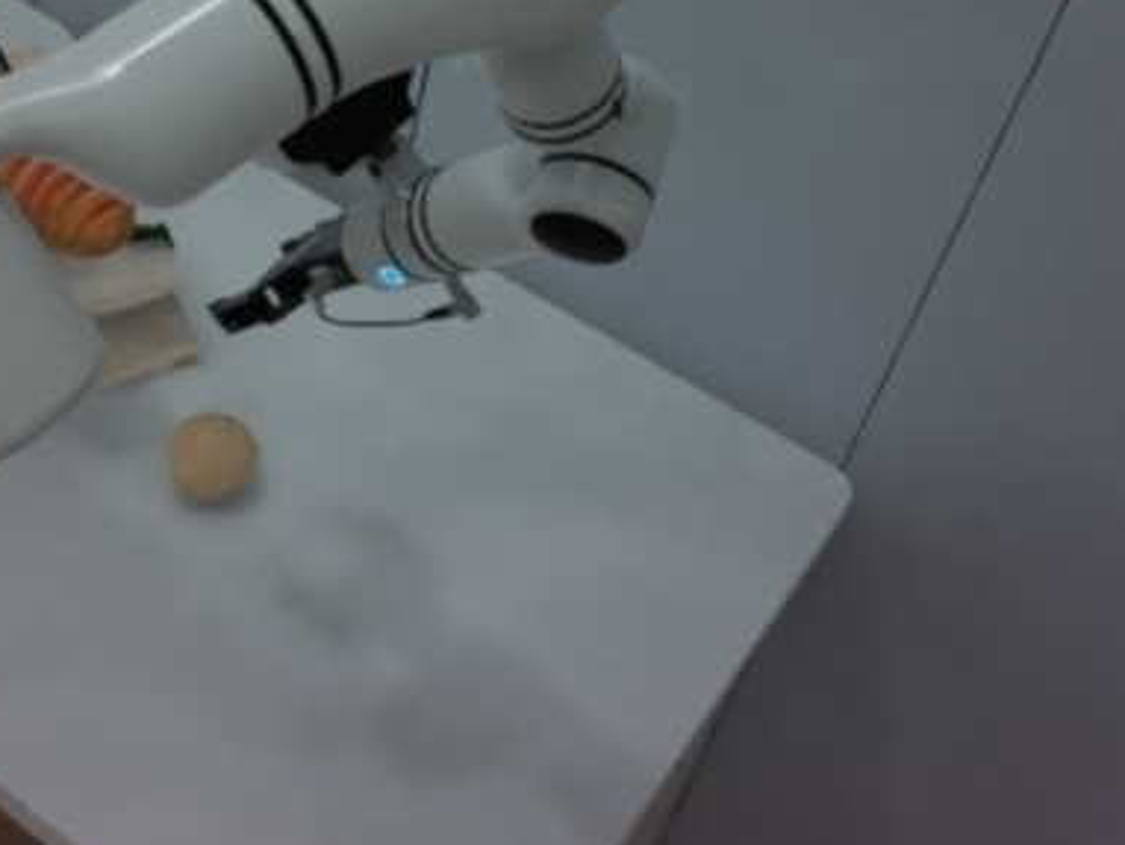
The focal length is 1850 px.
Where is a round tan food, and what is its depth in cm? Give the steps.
Location: (201, 443)
Opposite edges: (167, 454), (259, 454)
Size in the image = 259 - 167 = 92 px
Physical size: about 6.2 cm
Distance from the camera = focal length * physical size / size in the image = 1850 * 6.2 / 92 = 124.7 cm
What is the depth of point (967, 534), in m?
1.336
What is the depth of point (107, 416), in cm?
132.8
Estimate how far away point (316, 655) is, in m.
1.195
